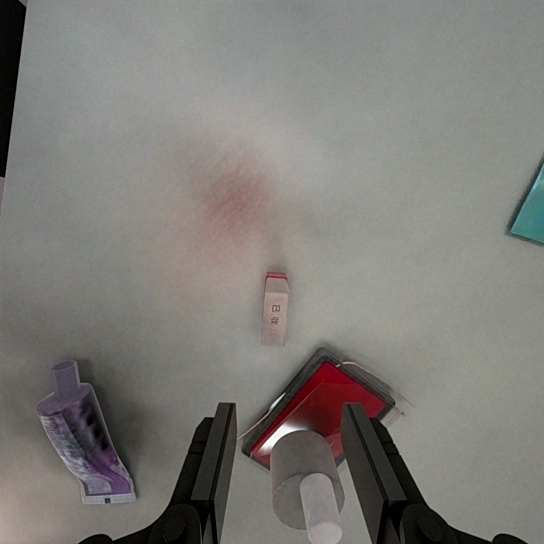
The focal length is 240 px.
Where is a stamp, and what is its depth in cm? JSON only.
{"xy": [276, 309], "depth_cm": 14.3}
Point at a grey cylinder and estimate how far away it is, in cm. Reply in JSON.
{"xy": [308, 458], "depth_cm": 18.3}
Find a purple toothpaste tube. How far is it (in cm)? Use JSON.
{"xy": [79, 445], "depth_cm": 20.2}
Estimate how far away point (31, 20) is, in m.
0.176
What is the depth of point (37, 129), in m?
0.188
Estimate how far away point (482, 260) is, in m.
0.202
